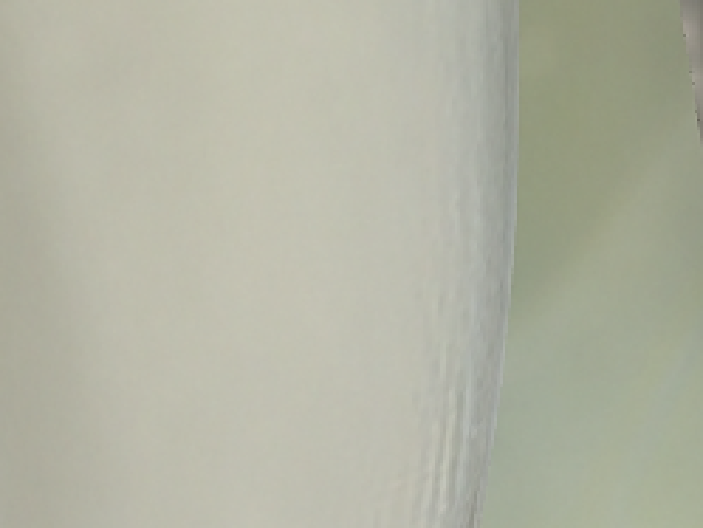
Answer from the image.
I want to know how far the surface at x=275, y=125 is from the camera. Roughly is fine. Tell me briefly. That's 10 cm.
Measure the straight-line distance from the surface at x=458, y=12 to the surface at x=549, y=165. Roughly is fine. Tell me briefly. It comes to 5 cm.
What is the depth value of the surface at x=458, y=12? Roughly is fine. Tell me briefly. It's roughly 10 cm from the lens.
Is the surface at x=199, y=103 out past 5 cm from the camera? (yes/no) Yes
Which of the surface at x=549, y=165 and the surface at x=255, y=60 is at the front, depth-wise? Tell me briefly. The surface at x=255, y=60 is closest.
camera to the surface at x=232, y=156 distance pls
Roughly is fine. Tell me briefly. It's roughly 10 cm from the lens.
